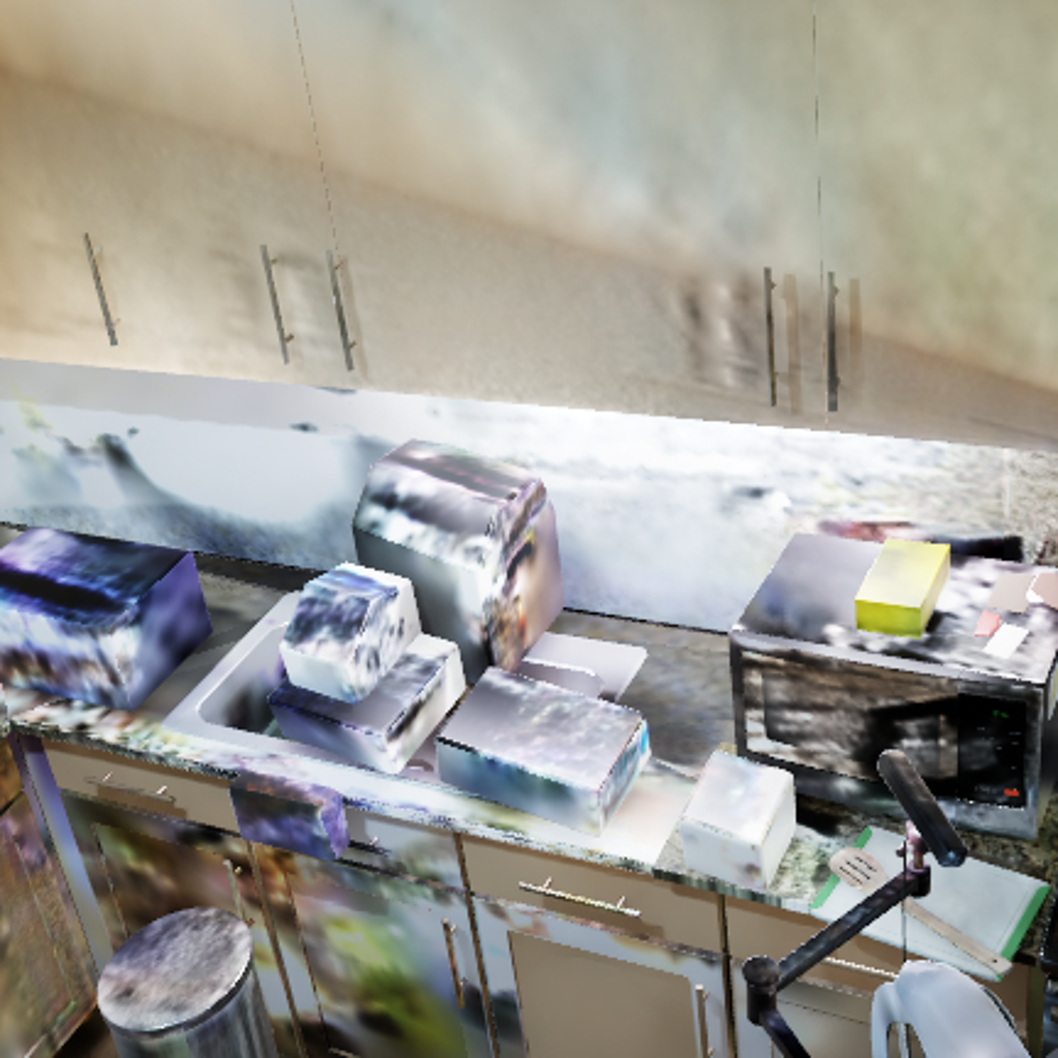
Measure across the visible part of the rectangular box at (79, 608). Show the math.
Real size ≈ 32.8 cm
Opposite edges: (65, 697), (91, 534)
Apparent size = √((91 − 65)² + (697 − 534)²) = 165 px
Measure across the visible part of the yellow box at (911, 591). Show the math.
Real size ≈ 10.5 cm
Opposite edges: (869, 572), (937, 603)
Apparent size = √((937 − 869)² + (603 − 572)²) = 75 px
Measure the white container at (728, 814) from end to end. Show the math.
Real size ≈ 18.1 cm
Opposite edges: (717, 878), (758, 762)
Apparent size = √((758 − 717)² + (878 − 762)²) = 123 px
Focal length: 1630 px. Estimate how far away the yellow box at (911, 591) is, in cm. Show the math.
Distance = focal length × real size ÷ apparent size = 1630 × 10.5 ÷ 75 = 228.2 cm
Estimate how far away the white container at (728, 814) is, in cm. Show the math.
Distance = focal length × real size ÷ apparent size = 1630 × 18.1 ÷ 123 = 239.9 cm
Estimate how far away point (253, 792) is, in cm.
266.8
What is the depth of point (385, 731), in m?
2.58
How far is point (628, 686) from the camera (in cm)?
278.6
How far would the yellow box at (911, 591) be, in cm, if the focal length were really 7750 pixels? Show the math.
Distance = focal length × real size ÷ apparent size = 7750 × 10.5 ÷ 75 = 1085.0 cm
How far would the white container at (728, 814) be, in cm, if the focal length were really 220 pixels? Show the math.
Distance = focal length × real size ÷ apparent size = 220 × 18.1 ÷ 123 = 32.4 cm
